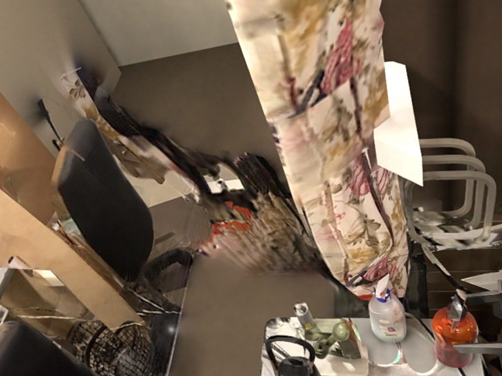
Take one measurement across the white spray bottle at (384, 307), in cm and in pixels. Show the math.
Actual size ≈ 7.0 cm
Endpoints: (369, 310), (402, 304)
Size in pixels = sqrt((402 - 369)^2 + (310 - 304)^2) = 34 px
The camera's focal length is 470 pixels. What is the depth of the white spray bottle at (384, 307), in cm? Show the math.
Depth = focal length * actual size / size in pixels = 470 * 7.0 / 34 = 96.8 cm
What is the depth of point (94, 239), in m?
1.55
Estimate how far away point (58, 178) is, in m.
1.46
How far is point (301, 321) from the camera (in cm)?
95.9
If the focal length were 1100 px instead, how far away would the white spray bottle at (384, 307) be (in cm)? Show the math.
Depth = focal length * actual size / size in pixels = 1100 * 7.0 / 34 = 226.5 cm
